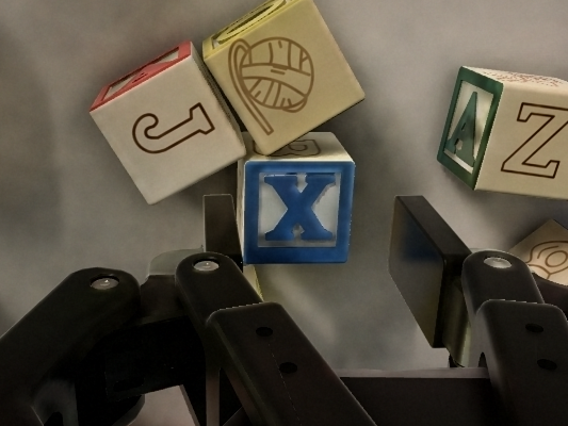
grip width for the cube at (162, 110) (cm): 3
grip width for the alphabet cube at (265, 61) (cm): 3
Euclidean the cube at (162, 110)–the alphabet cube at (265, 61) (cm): 3
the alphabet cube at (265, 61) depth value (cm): 17
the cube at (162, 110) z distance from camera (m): 0.17
